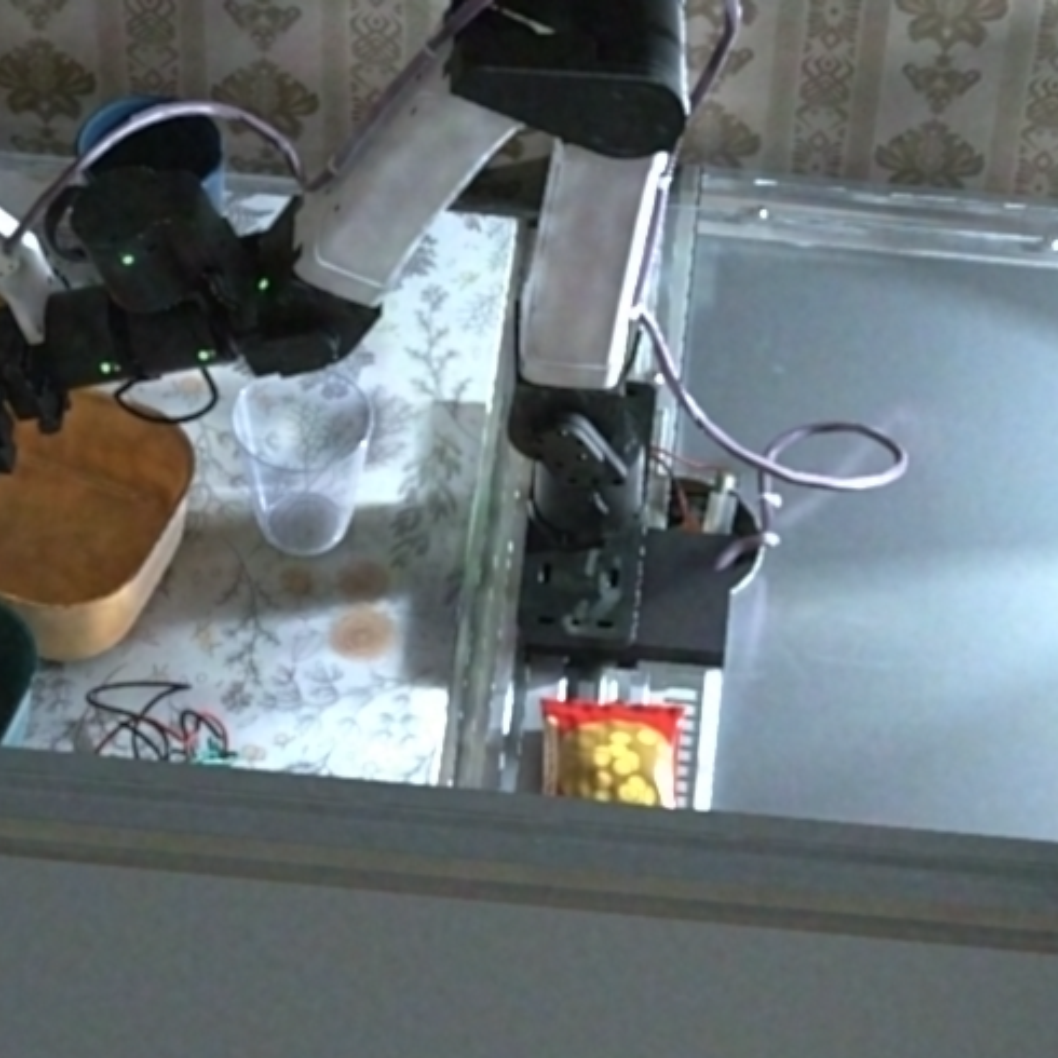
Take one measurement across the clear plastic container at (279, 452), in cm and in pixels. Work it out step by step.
Actual span ≈ 7.5 cm
Edges: (246, 477), (366, 444)
Apparent span = √((366 − 246)² + (477 − 444)²) = 124 px
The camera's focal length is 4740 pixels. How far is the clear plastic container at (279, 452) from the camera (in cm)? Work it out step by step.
Depth = focal length × actual span / apparent span = 4740 × 7.5 / 124 = 286.7 cm
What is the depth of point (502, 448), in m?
2.904
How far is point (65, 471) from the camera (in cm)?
282.8
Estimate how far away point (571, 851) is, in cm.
153.6
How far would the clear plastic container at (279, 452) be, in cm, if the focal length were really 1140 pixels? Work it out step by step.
Depth = focal length × actual span / apparent span = 1140 × 7.5 / 124 = 69.0 cm
